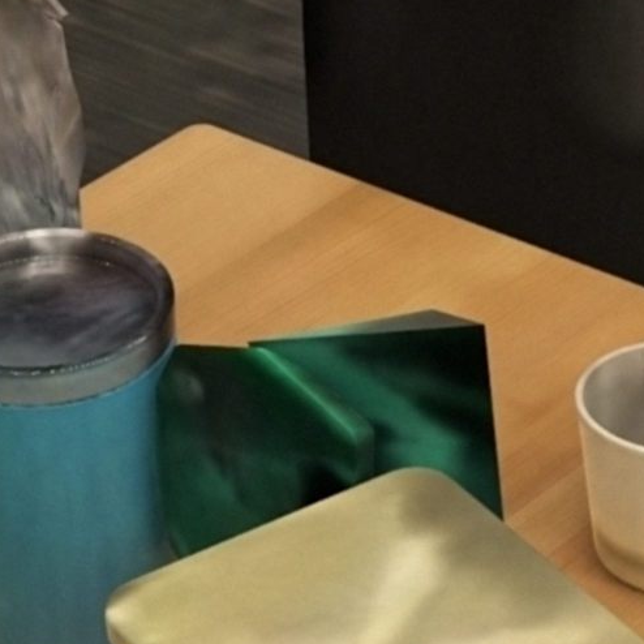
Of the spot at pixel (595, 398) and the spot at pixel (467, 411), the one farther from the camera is the spot at pixel (595, 398).
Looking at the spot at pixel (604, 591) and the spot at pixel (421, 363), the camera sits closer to the spot at pixel (421, 363).
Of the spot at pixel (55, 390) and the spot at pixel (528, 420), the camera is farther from the spot at pixel (528, 420).
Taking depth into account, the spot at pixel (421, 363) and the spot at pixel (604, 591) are 0.23 meters apart.
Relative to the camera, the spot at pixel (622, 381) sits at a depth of 1.29 meters.
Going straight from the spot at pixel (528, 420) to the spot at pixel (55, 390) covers 0.31 meters.
